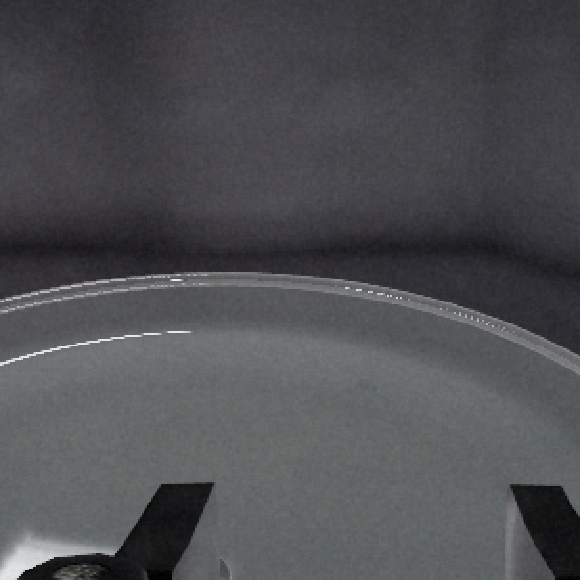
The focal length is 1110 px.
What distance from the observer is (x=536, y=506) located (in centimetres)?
13.1

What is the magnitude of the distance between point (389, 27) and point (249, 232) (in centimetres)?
8.0

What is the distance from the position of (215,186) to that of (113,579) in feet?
0.87

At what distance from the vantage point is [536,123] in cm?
33.3

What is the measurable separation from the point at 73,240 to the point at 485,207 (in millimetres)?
134

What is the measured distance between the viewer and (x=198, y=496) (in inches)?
5.41

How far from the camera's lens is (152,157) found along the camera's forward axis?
1.163 feet

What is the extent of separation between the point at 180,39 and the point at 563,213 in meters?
0.13

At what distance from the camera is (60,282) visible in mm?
359

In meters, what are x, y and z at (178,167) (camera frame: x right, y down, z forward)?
(-0.035, -0.039, 0.356)

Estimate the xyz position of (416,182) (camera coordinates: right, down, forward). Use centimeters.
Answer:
(4.0, -3.4, 35.4)

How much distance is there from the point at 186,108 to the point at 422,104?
0.07m

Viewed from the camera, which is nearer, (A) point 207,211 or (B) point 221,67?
(B) point 221,67

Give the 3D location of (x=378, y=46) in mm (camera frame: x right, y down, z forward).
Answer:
(26, -73, 335)

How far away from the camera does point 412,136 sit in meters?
0.35

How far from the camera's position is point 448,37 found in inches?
13.07

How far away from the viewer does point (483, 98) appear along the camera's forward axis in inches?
13.37

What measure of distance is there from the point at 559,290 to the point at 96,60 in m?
0.16

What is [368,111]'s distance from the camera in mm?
344
